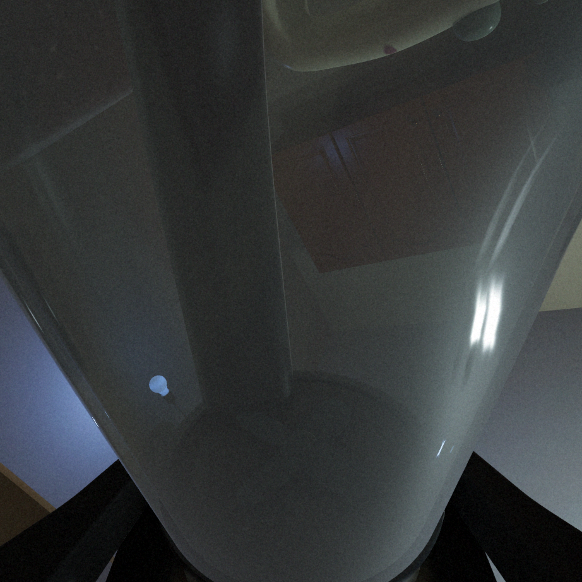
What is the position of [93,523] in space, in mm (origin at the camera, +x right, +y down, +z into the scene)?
(-29, 35, 68)

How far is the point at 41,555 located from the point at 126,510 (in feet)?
0.063

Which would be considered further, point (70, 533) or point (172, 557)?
point (172, 557)

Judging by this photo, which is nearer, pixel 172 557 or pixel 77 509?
pixel 77 509

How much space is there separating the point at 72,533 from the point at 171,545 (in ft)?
0.064

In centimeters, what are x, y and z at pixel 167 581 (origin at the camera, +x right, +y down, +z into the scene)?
(-2.5, 5.9, 9.3)

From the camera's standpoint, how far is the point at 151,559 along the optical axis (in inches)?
3.61

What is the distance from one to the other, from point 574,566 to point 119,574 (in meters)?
0.078

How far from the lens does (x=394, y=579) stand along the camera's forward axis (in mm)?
73

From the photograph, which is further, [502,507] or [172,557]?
[172,557]

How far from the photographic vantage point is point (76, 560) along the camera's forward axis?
63 mm

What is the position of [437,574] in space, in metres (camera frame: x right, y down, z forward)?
(0.030, 0.058, 0.094)

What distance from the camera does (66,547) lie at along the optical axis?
0.062m

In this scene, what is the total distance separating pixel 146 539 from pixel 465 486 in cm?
6.4

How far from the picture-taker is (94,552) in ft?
0.224

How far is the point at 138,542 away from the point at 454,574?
6.3cm

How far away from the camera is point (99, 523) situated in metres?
0.069

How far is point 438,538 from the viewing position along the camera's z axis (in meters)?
0.097

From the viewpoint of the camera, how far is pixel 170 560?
9.6cm

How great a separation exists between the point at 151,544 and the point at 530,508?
7.1cm

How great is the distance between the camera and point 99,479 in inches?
3.15
